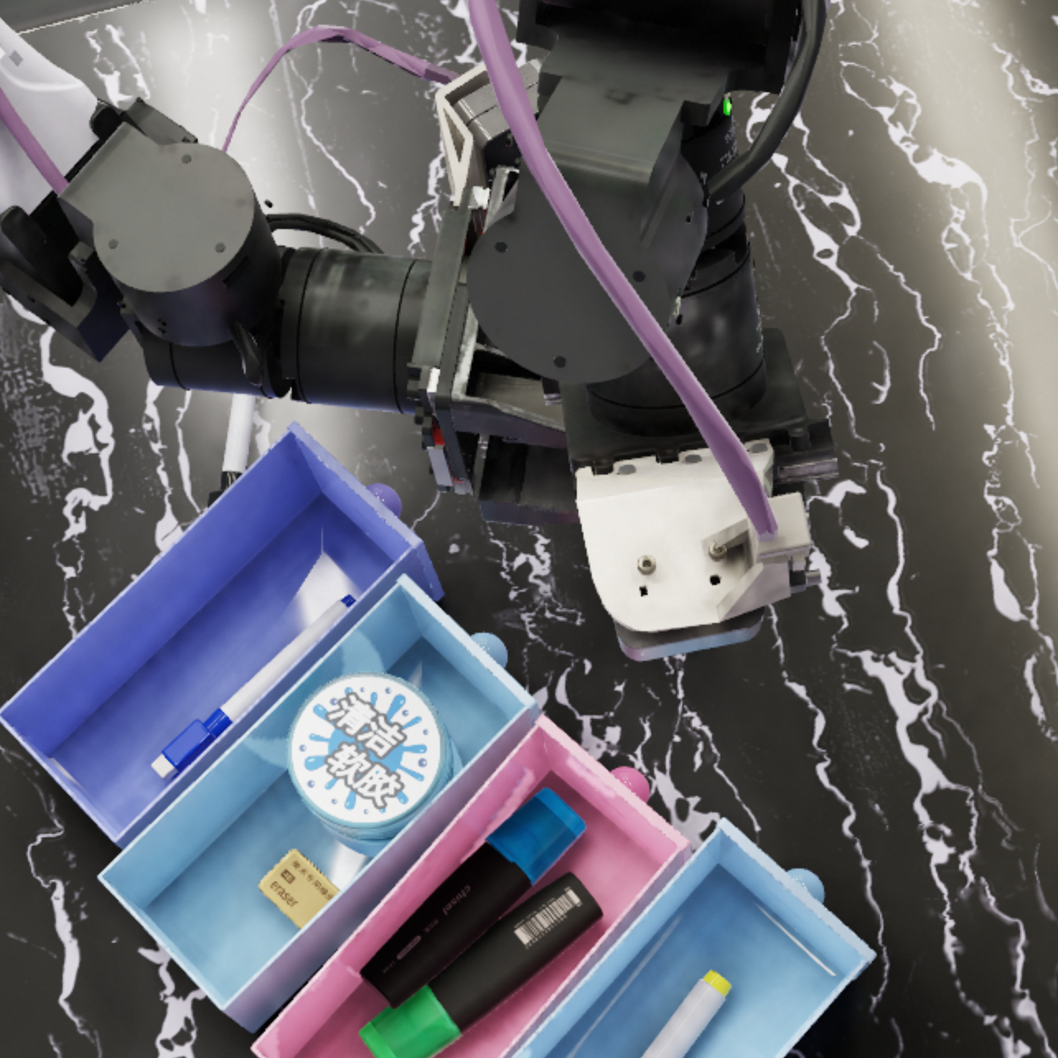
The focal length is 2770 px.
the black marker at (528, 955) width estimate ... 26 millimetres
estimated depth of the black marker at (528, 955) ... 1097 millimetres
real distance the black marker at (528, 955) to the black highlighter at (435, 935) ... 37 millimetres
